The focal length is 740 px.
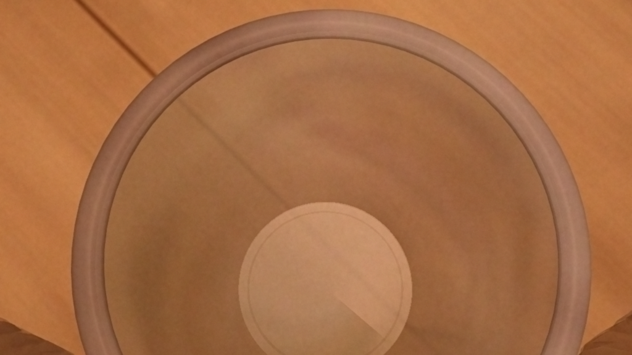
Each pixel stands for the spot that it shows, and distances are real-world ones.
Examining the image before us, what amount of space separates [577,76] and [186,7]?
15.5 cm

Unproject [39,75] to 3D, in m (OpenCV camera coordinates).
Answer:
(-0.107, -0.040, 0.286)

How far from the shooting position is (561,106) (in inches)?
11.12

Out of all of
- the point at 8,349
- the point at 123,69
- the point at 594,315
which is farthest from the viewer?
the point at 123,69

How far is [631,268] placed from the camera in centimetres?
26.9

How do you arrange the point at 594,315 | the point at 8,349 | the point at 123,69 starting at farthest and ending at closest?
the point at 123,69 > the point at 594,315 > the point at 8,349

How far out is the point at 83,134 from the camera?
0.281 meters

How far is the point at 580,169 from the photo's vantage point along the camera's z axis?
27.7cm

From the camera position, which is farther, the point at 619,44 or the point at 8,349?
the point at 619,44

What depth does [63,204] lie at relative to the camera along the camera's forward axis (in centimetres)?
27.5

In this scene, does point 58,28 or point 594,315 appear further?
point 58,28

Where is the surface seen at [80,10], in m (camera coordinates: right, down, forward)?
(-0.093, -0.066, 0.291)

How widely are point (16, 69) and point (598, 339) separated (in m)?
0.256

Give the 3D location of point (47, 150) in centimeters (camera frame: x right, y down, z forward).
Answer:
(-10.2, -1.0, 27.9)

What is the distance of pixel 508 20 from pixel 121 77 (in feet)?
0.503

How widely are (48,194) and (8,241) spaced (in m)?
0.022

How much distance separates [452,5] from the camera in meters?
0.291

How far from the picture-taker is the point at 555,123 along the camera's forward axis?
28.1cm

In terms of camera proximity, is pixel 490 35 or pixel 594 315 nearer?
pixel 594 315

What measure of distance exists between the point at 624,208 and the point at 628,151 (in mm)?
22

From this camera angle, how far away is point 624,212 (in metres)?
0.274

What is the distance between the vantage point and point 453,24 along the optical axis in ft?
0.950

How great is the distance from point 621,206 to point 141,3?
0.201 meters
